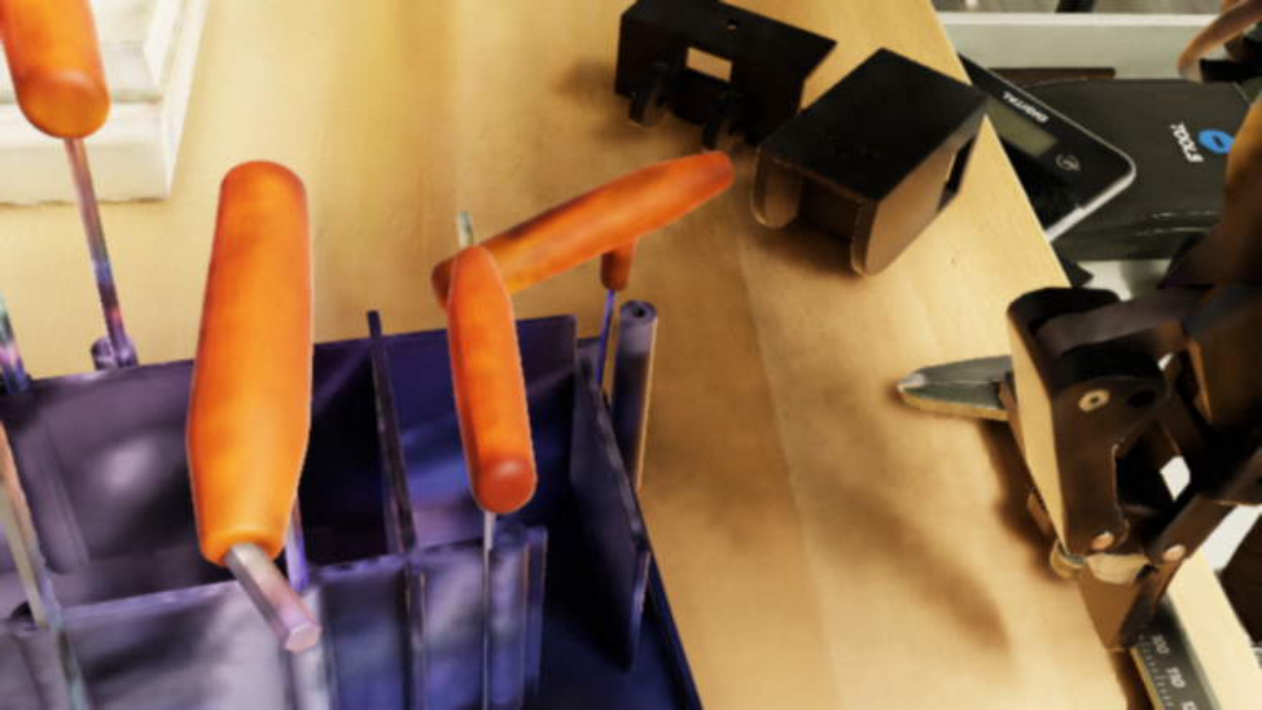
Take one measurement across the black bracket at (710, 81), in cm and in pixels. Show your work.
True span ≈ 4.6 cm
Edge pixels: (696, 124), (737, 6)
Span in the image = sqrt((737 - 696)^2 + (124 - 6)^2) = 125 px
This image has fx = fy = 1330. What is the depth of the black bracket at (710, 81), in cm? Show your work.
Depth = focal length * true span / span in the image = 1330 * 4.6 / 125 = 48.9 cm
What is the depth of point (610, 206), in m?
0.297
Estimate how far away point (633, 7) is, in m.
0.501
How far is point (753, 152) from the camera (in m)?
0.502
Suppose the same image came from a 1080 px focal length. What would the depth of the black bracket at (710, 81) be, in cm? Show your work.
Depth = focal length * true span / span in the image = 1080 * 4.6 / 125 = 39.7 cm
